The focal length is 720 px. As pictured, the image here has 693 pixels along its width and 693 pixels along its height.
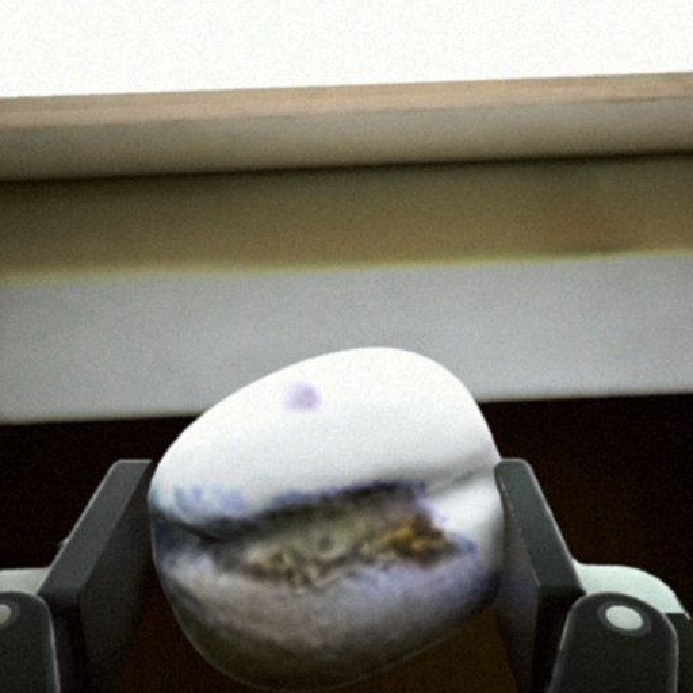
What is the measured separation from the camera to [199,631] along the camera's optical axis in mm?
110

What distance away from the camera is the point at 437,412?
113 mm

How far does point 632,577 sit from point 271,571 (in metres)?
0.05

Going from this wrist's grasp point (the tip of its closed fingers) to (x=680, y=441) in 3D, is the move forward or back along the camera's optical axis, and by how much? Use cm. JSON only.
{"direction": "forward", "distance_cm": 66.9}

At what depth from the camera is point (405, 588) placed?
0.11 m

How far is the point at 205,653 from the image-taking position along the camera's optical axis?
11.2cm

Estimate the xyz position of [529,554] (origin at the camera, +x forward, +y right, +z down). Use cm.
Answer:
(9.8, 2.5, 2.8)

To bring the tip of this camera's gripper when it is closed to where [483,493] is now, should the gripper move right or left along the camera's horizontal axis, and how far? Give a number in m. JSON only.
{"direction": "right", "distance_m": 0.026}

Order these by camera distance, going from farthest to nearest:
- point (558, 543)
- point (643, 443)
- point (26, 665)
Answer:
point (643, 443)
point (558, 543)
point (26, 665)

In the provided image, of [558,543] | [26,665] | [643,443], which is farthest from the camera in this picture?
[643,443]

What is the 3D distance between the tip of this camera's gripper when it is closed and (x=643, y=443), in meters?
0.86

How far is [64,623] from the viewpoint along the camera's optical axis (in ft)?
0.30

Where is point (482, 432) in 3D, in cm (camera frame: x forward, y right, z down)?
(11.7, 2.2, 1.4)

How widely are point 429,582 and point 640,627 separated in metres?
0.03

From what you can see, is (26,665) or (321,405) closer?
(26,665)

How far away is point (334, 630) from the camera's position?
0.347 ft

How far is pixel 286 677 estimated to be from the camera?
109 millimetres

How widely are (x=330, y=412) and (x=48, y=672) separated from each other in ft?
0.17

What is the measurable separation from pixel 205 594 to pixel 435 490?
0.126 feet

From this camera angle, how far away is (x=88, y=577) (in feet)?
0.31

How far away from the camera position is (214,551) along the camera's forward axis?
11.0 centimetres

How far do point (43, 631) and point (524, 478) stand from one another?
74mm

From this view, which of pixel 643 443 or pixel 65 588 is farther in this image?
pixel 643 443

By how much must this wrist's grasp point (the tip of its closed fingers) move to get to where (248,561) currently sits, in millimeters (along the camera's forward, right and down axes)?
(-27, -10, 4)

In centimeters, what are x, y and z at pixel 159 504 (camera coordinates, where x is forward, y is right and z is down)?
(11.2, -2.9, 2.5)

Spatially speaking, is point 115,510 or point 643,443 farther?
point 643,443
